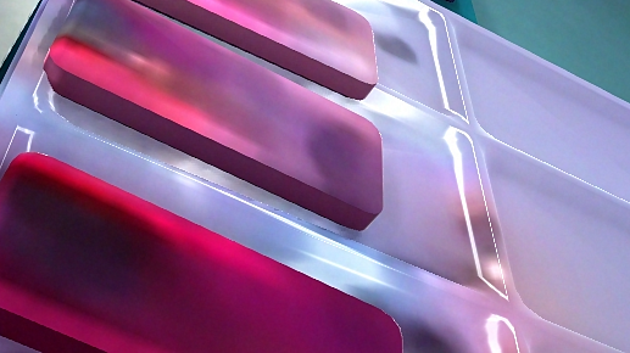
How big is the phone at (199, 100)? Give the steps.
Real span: about 11.5 cm
Edge pixels: (59, 30), (383, 192)
Span in pixels = sqrt((383 - 59)^2 + (192 - 30)^2) = 362 px
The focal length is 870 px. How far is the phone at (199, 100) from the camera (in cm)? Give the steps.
Distance = focal length * real span / span in pixels = 870 * 11.5 / 362 = 27.6 cm
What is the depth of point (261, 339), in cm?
21.5
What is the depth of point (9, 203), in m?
0.206
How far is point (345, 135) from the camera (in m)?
0.300
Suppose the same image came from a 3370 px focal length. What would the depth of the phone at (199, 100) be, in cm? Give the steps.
Distance = focal length * real span / span in pixels = 3370 * 11.5 / 362 = 107.1 cm
